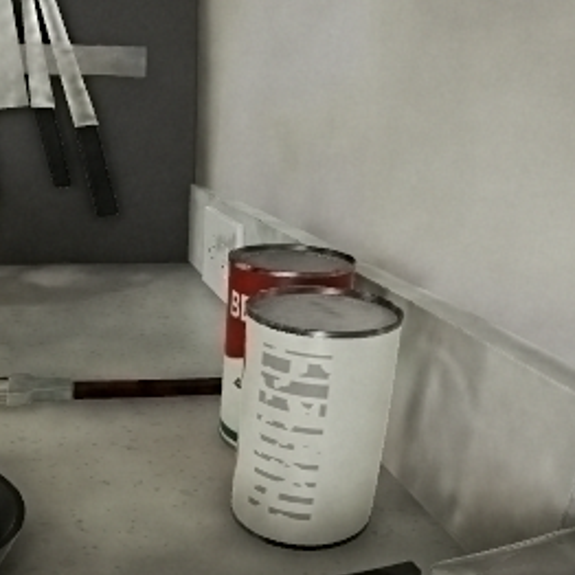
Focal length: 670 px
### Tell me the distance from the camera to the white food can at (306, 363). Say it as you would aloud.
two hundred eighty-five millimetres

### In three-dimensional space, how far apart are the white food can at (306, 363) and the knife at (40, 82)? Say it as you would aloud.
six hundred six millimetres

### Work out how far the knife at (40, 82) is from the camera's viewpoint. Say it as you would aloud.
seven hundred thirty-four millimetres

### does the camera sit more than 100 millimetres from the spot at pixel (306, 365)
yes

